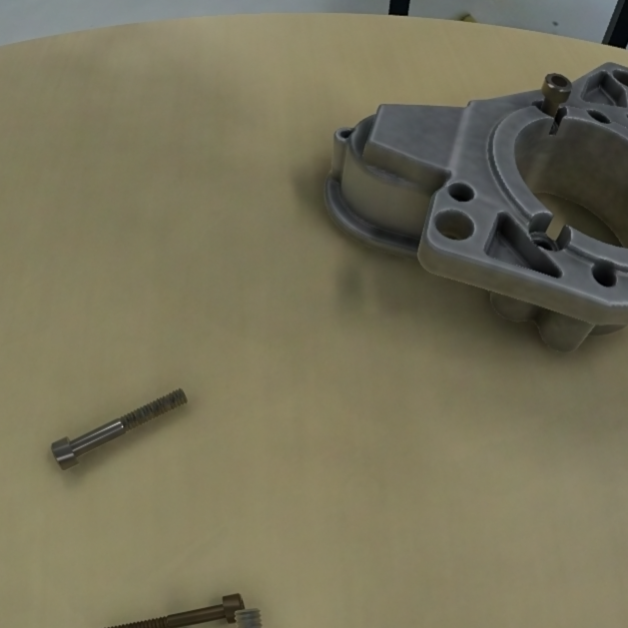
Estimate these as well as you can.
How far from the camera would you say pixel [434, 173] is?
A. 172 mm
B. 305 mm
A

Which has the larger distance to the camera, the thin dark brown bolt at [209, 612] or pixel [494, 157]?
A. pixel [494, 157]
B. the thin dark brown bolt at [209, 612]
A

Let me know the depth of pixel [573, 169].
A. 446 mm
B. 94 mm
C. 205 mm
C

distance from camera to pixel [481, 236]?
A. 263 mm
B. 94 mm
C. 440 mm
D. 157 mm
D

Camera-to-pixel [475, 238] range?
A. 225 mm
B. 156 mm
B

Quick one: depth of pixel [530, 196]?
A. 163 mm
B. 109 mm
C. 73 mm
A

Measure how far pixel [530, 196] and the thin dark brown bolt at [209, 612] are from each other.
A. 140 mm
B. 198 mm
A

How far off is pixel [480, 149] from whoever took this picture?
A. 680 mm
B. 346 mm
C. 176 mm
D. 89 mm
C

